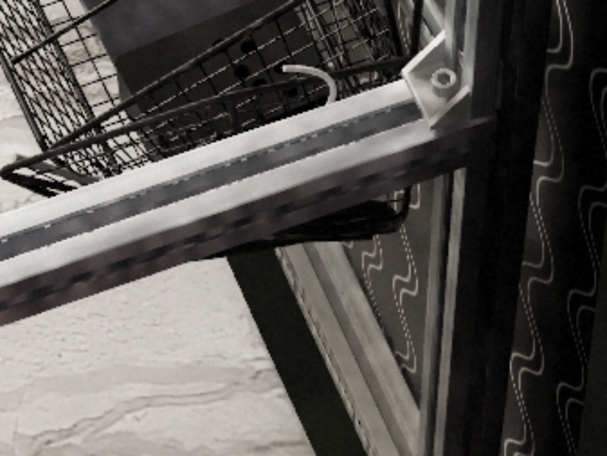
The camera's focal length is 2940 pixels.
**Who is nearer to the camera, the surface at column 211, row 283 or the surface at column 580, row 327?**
the surface at column 580, row 327

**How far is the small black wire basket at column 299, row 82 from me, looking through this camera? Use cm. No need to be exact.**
111 cm

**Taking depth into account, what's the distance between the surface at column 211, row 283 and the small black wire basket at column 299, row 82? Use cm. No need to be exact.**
43 cm

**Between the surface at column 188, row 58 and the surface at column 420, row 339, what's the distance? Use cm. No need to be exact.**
31 cm

